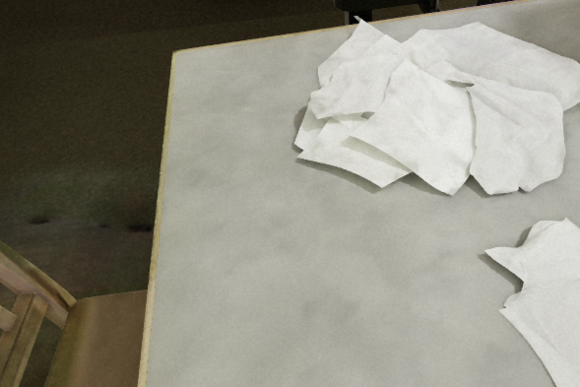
[request] How broad is the crumpled white tissues at [418, 119], in metres? Leave out the unit.
[reply] 0.112
[request] Measure the straight-line distance from the crumpled white tissues at [418, 119] to the crumpled tissue at [524, 161]. (Unit: metres) Leave out the unit.
[reply] 0.115
[request] What is the distance between the camera and the crumpled tissue at [524, 161], in metres? Leave out the unit.
[reply] 0.461
[request] How far does the camera sit from the crumpled white tissues at [418, 119], in metres? Leave out the unit.
[reply] 0.486
